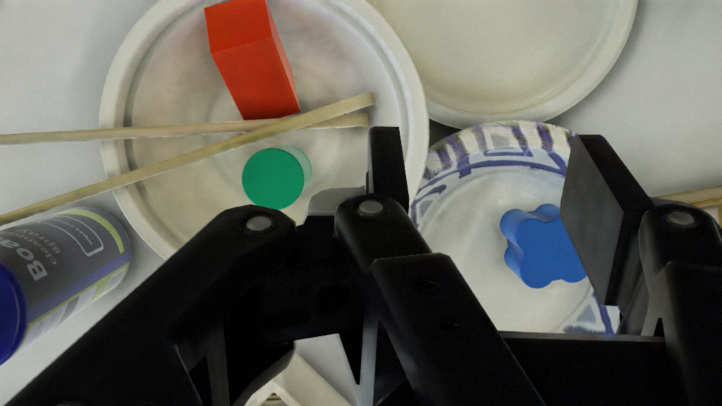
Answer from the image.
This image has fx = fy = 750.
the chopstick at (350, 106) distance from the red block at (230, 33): 7.5 centimetres.
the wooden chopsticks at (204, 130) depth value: 36.5 centimetres.
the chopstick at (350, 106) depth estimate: 38.8 centimetres.
